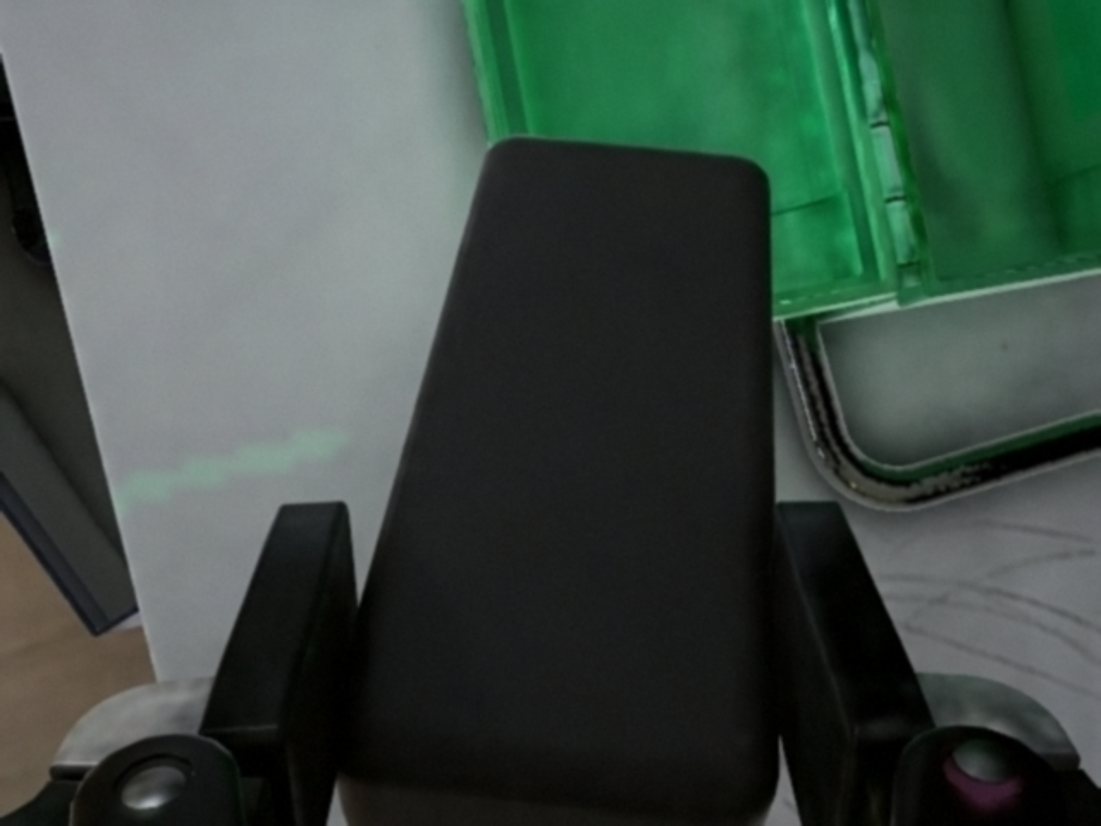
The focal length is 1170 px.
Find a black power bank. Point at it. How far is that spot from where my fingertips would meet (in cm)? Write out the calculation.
Where the fingertips would meet: pixel (561, 561), depth ≈ 13.2 cm
Black power bank: pixel (611, 394), depth ≈ 14.5 cm
Ahead = object depth − fingertip depth = 14.5 − 13.2 = 1.3 cm
Right of the fingertips ≈ 0.6 cm
Down from the fingertips ≈ -1.9 cm
Total distance = √(ahead² + right² + down²) = √(1.3² + 0.6² + (-1.9)²) = 2.4 cm
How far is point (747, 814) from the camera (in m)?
0.11
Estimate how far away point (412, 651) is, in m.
0.12
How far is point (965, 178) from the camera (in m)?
0.29
